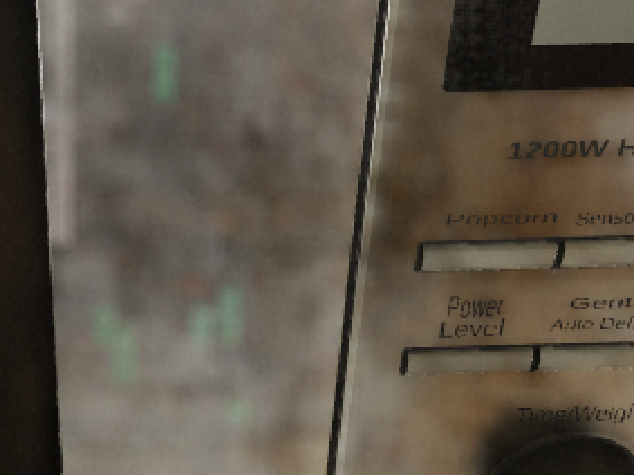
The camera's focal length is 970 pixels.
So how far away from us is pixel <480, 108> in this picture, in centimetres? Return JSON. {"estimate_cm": 15.3}
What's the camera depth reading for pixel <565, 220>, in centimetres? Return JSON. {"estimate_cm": 16.6}
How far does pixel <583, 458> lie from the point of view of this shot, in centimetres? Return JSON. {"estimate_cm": 18.6}
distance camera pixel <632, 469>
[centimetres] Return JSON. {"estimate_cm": 19.0}
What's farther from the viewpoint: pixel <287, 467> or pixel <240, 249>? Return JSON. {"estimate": "pixel <287, 467>"}
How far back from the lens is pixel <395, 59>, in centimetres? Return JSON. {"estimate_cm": 14.7}
